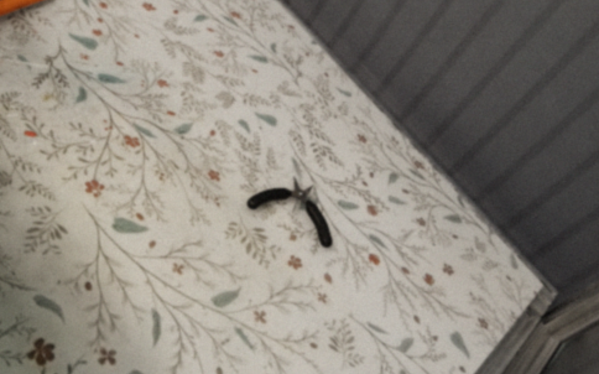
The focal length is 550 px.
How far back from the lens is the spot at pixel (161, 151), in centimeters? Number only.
57.9
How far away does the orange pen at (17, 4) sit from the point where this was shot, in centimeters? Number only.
60.2
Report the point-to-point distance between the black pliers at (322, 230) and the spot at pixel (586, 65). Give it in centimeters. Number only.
38.4
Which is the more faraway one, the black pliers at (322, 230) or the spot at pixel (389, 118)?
spot at pixel (389, 118)
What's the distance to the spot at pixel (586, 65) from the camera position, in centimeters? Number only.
66.5
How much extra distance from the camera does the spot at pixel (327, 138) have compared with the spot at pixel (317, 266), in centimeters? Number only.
14.7
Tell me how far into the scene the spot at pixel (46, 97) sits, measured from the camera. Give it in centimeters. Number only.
55.6
